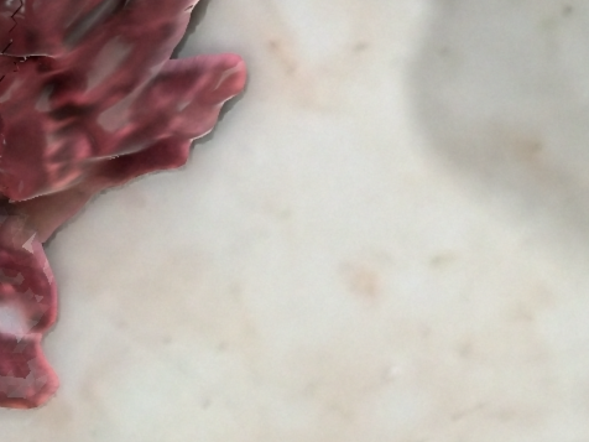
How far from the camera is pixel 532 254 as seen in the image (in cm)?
69.5

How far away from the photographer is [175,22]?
69.3 cm

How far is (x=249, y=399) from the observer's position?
68.9 cm

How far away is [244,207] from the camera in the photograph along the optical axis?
0.697m

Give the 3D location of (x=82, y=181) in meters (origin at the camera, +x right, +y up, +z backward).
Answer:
(-0.051, 0.010, -0.690)

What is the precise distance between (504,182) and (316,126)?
48 millimetres

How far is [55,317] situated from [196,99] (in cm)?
6.3

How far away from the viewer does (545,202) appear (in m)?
0.697

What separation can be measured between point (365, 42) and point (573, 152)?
0.058 meters

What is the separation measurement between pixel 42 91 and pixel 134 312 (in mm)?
61

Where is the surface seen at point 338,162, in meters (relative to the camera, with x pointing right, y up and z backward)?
(0.011, 0.014, -0.699)

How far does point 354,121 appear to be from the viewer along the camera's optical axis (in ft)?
2.299

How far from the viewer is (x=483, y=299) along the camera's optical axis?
694 mm

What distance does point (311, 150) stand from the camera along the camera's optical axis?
70.0cm

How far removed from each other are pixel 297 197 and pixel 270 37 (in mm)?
40

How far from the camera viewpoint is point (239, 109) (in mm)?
701

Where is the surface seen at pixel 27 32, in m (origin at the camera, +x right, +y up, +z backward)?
(-0.060, 0.043, -0.647)
